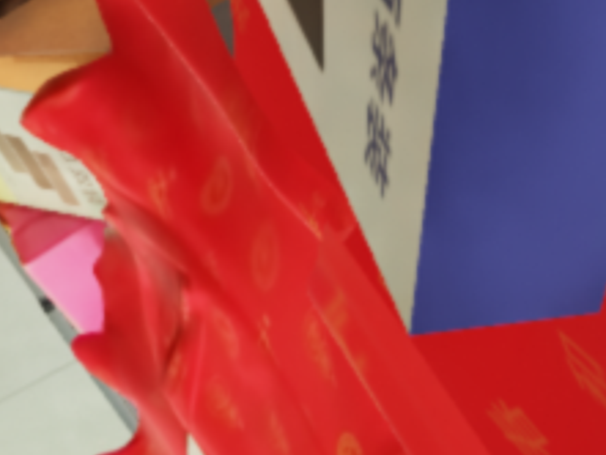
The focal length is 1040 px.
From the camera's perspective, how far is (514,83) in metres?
0.123

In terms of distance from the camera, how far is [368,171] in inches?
6.20

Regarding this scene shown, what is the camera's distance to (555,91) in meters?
0.126

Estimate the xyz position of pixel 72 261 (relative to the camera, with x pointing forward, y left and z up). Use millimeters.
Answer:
(622, 139, -20)

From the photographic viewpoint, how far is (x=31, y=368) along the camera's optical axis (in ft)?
3.255

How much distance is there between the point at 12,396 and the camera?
1.004 meters

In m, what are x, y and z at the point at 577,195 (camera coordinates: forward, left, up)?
(0.138, -0.036, 0.004)

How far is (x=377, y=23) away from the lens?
0.464 ft

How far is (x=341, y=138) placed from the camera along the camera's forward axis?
0.564 ft

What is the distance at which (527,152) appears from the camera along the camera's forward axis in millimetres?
131

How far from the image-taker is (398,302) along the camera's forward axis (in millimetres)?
152
